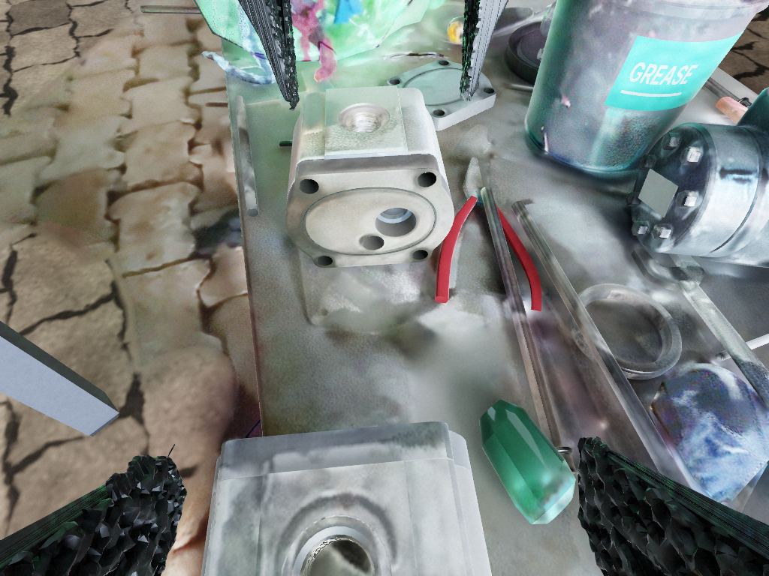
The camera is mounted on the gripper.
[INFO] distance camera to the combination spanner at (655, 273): 27 centimeters
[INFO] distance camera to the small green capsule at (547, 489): 18 centimeters
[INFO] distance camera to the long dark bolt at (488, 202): 30 centimeters
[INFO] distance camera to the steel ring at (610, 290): 26 centimeters
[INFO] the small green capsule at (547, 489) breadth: 3 centimeters
